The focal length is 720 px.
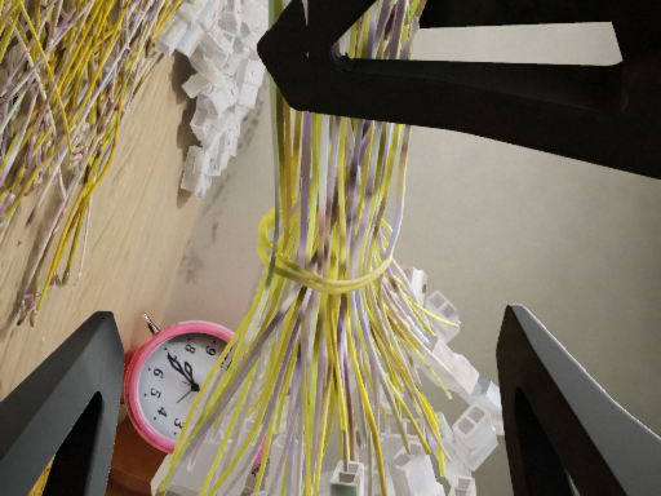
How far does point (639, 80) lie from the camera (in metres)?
0.095

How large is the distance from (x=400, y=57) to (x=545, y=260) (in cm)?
41.0

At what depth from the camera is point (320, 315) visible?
0.174 m

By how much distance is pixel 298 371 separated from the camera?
0.184 meters

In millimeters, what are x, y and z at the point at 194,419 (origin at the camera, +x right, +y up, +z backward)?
(-43, -54, -229)

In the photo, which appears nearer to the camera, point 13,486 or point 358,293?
point 13,486

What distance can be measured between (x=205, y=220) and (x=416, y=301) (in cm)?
35.4

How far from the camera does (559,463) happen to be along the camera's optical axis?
0.123m

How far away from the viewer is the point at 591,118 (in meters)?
0.103

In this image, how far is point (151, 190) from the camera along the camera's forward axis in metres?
0.421

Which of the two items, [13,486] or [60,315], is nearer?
[13,486]

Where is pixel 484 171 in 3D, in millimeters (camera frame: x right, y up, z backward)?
(109, 54, -509)

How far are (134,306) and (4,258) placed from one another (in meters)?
0.190

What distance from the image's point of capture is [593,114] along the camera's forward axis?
10.3 cm

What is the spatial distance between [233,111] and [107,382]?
0.332 m

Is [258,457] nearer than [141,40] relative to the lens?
No

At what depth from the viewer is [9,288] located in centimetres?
29.9
